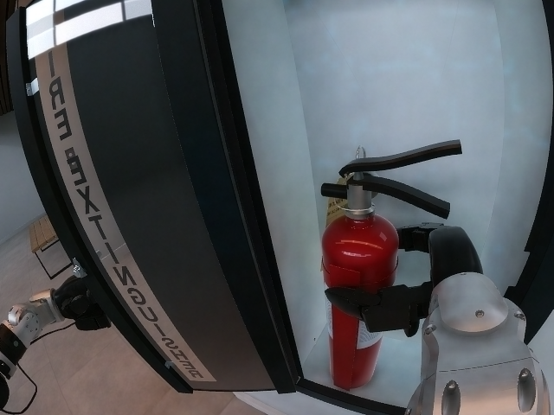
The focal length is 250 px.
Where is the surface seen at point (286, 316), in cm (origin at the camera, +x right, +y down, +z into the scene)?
(1.2, 13.0, 27.5)

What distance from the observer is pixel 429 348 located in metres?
0.083

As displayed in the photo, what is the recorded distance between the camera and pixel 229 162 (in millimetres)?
176

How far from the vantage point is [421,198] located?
169 millimetres

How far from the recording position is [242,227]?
0.189m

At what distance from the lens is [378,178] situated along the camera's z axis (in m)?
0.194

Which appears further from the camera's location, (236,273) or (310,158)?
(310,158)

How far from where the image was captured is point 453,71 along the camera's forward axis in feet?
0.580

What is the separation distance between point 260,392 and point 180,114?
872 mm

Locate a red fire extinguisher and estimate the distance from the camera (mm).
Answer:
(364, 255), 195 mm

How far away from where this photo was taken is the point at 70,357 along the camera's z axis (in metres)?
1.044

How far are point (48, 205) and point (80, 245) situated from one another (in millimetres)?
57

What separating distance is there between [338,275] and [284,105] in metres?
0.181

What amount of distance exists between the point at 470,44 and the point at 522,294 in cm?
22.5

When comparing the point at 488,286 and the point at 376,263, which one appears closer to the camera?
the point at 488,286

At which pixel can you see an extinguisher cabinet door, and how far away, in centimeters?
(106, 91), 14.9 centimeters

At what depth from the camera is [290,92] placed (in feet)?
0.850

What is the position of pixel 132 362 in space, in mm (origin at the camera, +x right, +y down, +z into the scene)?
(-829, 894, 1067)

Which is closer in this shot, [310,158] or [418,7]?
[418,7]
